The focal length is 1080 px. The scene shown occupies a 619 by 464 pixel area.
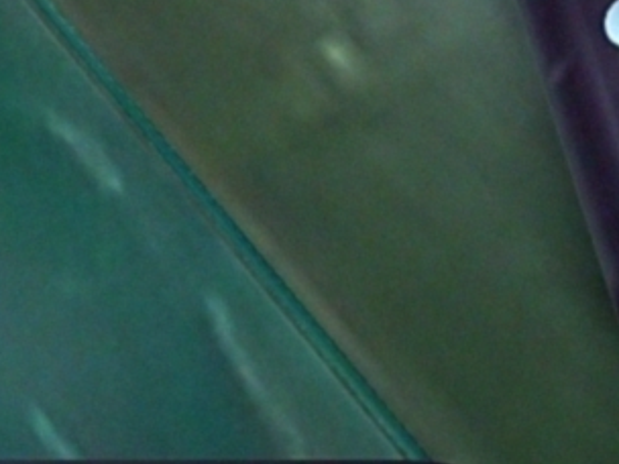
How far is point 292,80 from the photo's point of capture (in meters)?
0.254

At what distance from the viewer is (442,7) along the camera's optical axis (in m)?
0.257

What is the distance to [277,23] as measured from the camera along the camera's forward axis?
10.27 inches

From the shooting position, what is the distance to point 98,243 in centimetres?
24.3

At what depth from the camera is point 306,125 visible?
0.249 m

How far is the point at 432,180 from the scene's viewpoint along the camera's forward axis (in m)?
0.240

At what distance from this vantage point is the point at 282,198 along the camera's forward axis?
24.3 cm

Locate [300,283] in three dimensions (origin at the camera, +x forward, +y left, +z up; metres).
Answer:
(0.235, 0.002, -0.011)

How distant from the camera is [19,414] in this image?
23.0 cm

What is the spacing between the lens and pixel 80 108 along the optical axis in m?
0.257

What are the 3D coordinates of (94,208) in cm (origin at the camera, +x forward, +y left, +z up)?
(24.6, 4.9, 0.5)
